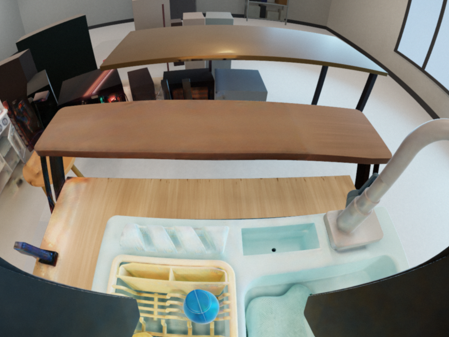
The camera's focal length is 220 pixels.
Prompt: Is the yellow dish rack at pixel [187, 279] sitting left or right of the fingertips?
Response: left

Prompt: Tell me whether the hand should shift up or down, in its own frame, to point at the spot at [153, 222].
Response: down

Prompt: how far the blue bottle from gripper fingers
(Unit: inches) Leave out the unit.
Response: 2.4

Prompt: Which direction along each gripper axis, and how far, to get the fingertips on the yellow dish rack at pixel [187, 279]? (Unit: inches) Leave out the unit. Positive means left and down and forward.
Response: (1.3, 3.2, 5.3)

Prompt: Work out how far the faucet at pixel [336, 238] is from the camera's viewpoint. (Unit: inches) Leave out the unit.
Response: 8.6

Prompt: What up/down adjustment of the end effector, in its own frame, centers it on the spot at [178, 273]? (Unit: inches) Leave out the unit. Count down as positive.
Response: 2.7

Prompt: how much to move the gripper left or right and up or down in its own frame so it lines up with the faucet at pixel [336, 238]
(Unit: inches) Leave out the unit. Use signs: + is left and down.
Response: (-5.5, 1.6)

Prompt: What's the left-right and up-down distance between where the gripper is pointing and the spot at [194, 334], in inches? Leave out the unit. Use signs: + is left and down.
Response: (1.0, 5.8)

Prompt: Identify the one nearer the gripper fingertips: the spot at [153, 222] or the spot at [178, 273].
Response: spot at [178, 273]

